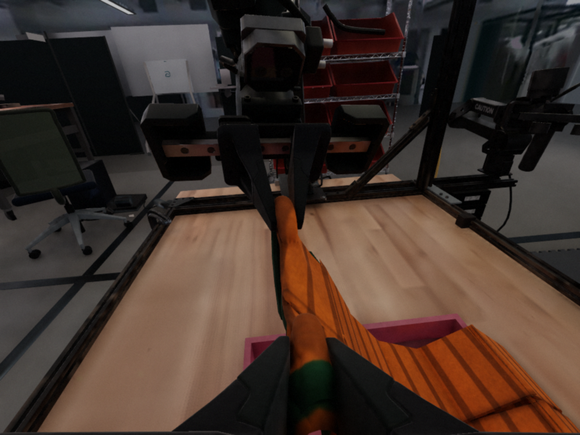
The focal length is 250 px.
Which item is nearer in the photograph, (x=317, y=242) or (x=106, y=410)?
(x=106, y=410)

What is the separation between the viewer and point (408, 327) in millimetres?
325

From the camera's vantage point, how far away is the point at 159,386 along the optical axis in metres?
0.308

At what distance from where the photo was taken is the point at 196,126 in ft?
0.645

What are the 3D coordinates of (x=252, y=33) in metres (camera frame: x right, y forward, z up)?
(-0.023, 0.157, 0.115)

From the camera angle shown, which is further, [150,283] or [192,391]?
[150,283]

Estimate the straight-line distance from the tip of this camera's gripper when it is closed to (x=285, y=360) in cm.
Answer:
2.6

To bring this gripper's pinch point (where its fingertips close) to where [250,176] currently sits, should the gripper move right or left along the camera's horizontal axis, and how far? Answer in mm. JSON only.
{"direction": "left", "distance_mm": 34}

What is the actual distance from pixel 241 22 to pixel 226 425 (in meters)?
0.197

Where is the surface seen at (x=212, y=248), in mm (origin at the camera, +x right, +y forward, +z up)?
(-174, 561, -69)

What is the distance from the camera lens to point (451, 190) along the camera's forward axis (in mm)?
755

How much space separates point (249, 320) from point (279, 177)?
0.575 m

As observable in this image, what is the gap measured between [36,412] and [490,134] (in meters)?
1.112

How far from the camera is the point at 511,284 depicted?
424 mm

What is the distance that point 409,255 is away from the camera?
50.5 cm

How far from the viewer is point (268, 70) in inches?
6.83

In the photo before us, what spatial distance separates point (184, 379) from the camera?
0.313 meters

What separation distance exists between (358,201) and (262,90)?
58.5 cm

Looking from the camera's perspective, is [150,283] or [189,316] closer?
[189,316]

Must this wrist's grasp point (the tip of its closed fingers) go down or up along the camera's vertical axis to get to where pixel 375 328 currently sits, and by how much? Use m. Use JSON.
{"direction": "down", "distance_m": 0.090}

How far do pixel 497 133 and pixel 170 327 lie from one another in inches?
36.86

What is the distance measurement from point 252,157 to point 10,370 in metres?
1.762

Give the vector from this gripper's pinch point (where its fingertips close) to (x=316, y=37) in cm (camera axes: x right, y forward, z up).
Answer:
(1.2, 7.9, 17.5)

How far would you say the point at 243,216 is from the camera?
689mm

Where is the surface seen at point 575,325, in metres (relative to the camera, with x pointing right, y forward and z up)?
(0.401, 0.352, -0.152)

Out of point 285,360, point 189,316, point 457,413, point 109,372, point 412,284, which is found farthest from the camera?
point 412,284

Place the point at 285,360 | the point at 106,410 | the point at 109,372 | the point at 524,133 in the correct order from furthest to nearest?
the point at 524,133 → the point at 109,372 → the point at 106,410 → the point at 285,360
